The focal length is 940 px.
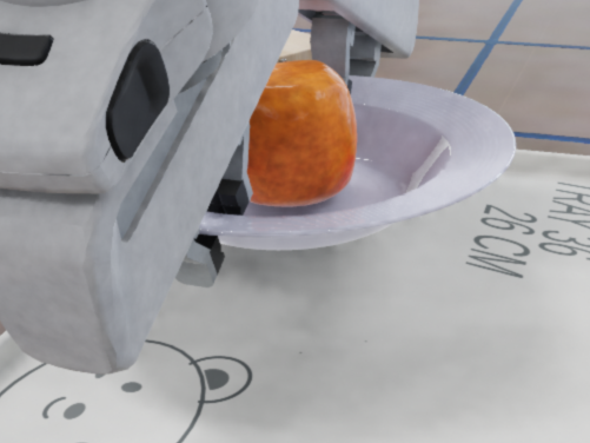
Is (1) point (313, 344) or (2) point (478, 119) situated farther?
(2) point (478, 119)

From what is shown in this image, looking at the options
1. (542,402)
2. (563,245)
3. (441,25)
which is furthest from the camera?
(441,25)

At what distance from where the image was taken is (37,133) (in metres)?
0.241

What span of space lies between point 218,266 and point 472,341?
0.407 ft

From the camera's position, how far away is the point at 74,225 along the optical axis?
258mm

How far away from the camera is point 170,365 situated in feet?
1.354

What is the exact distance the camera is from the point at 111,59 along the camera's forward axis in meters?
0.245

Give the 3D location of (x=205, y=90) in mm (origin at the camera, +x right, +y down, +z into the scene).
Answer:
(-32, -47, 333)

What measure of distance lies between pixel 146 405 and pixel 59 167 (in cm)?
17.1

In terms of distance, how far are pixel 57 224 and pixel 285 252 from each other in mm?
255

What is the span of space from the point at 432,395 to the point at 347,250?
13.4cm

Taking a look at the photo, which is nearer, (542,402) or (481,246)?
(542,402)

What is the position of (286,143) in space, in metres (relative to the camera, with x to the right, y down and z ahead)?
(-0.004, -0.036, 0.428)

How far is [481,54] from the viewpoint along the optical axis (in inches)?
33.47

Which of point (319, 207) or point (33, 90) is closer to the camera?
point (33, 90)

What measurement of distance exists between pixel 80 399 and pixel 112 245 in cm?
14.1

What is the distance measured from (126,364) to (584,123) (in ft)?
1.578

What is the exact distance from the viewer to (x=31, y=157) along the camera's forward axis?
24.1cm

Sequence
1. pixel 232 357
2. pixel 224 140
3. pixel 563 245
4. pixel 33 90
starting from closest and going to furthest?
pixel 33 90 < pixel 224 140 < pixel 232 357 < pixel 563 245

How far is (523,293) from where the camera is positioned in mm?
460

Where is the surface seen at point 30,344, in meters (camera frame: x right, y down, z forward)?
(-0.084, 0.039, 0.297)

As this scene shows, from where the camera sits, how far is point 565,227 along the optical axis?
524 millimetres

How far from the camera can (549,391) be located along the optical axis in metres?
0.389
